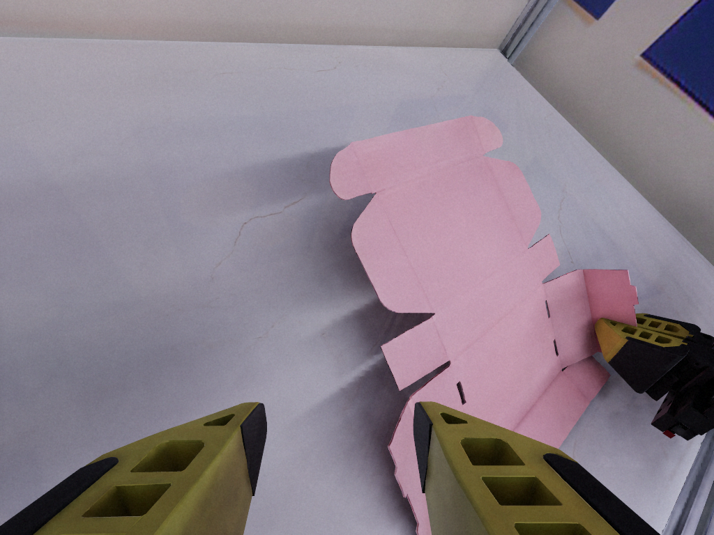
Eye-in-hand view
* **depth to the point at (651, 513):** 0.282 m
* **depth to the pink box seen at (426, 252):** 0.240 m
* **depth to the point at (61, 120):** 0.287 m
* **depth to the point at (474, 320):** 0.251 m
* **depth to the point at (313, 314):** 0.273 m
